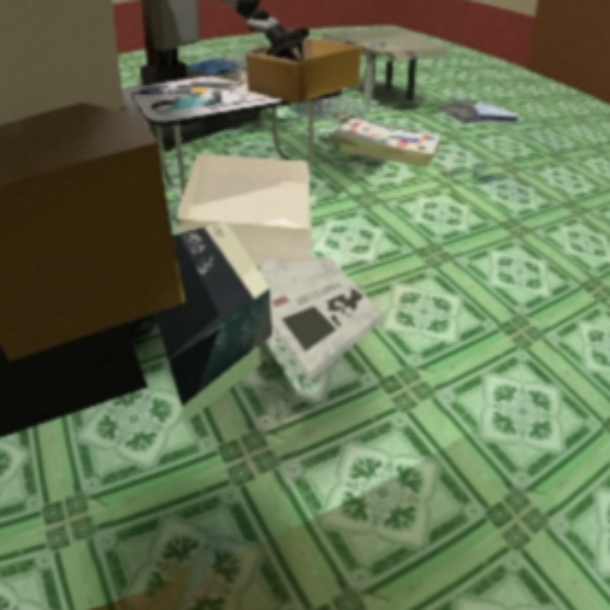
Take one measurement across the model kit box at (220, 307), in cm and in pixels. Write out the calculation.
Real span ≈ 20.6 cm
Opposite edges: (158, 325), (269, 294)
Span in the image = √((269 − 158)² + (325 − 294)²) = 115 px
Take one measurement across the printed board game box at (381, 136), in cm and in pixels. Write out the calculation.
Real span ≈ 37.9 cm
Opposite edges: (337, 129), (438, 147)
Span in the image = √((438 − 337)² + (147 − 129)²) = 103 px
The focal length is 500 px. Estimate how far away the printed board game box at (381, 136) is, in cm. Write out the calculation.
Distance = focal length × real span ÷ span in the image = 500 × 37.9 ÷ 103 = 184.0 cm
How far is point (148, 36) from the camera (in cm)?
171.9
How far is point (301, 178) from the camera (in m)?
1.46
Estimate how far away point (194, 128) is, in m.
1.71
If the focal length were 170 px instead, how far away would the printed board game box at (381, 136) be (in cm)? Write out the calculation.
Distance = focal length × real span ÷ span in the image = 170 × 37.9 ÷ 103 = 62.6 cm
